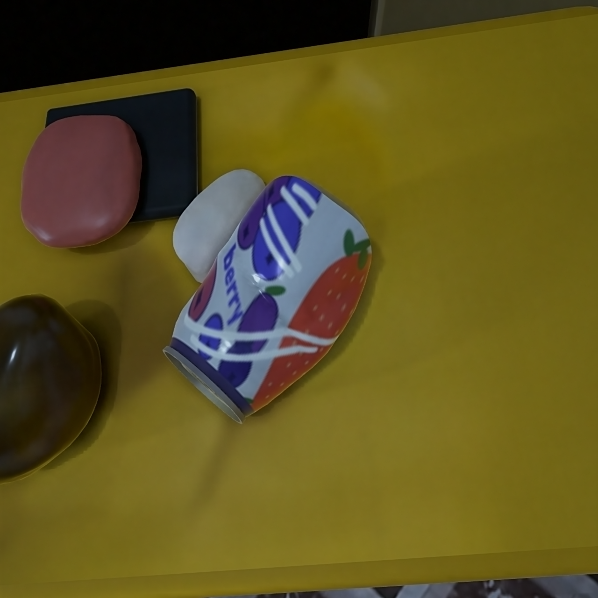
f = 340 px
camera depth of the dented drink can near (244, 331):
6 in.
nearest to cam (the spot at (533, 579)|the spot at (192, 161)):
The spot at (192, 161).
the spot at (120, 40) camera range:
14 in.
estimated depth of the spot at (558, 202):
9 in.
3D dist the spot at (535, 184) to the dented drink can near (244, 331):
8 in.
